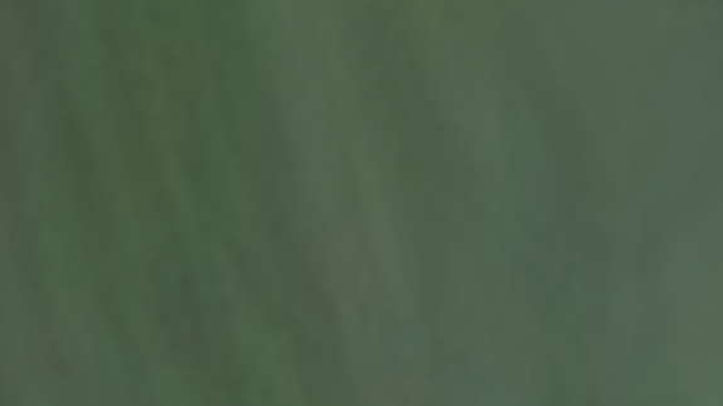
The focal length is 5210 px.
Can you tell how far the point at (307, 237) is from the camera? 611 millimeters
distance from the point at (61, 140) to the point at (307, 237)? 35 millimeters
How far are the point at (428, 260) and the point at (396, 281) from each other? 5 millimeters
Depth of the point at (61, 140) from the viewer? 593 millimeters
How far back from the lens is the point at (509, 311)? 633 millimeters
